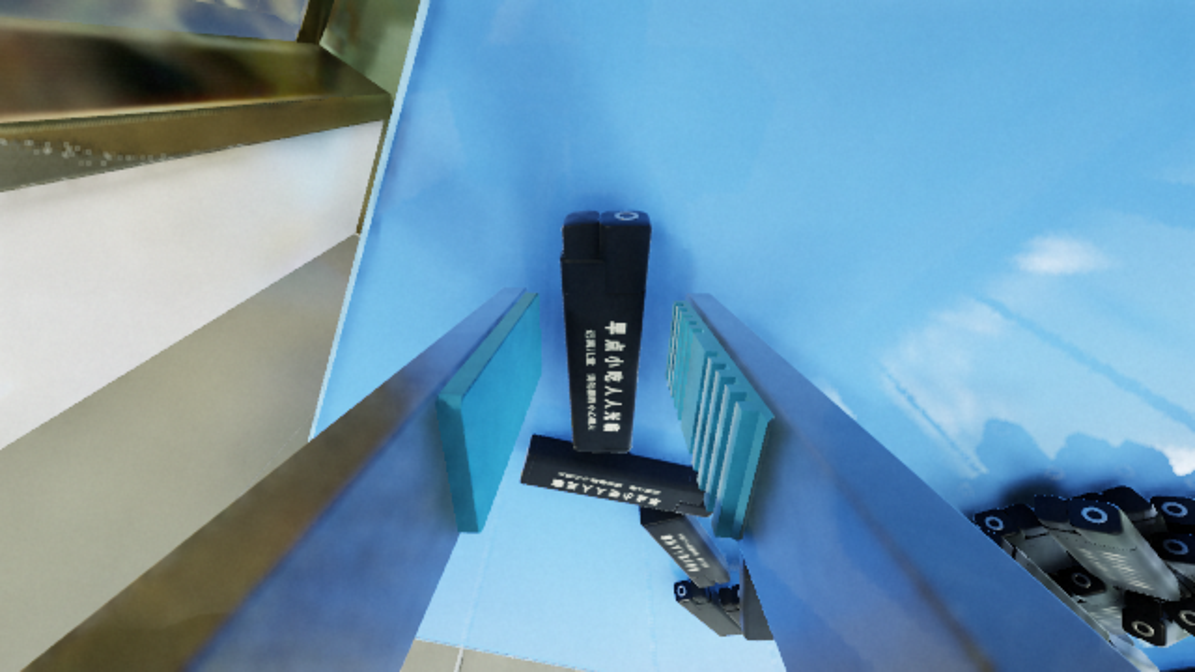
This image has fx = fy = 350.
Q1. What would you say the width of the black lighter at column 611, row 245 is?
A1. 2.0 cm.

